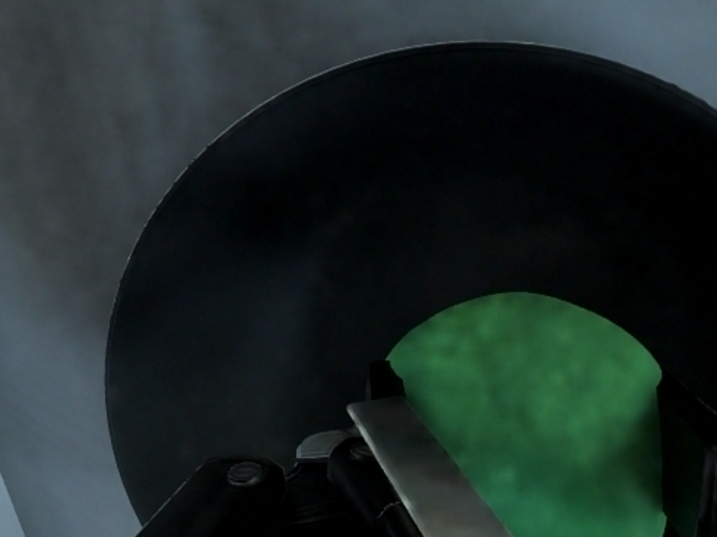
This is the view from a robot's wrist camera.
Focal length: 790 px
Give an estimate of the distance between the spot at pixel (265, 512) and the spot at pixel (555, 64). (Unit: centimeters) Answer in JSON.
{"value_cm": 10.2}
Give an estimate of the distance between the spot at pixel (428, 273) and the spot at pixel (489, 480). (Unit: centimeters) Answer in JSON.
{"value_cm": 9.8}
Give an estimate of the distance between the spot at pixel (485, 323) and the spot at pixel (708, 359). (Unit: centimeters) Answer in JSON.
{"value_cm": 9.4}
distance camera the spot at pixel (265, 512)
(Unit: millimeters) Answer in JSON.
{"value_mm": 112}
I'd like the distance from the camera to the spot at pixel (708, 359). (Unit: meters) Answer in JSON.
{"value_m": 0.213}
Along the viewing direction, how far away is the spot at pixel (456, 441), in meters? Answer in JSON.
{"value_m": 0.143}
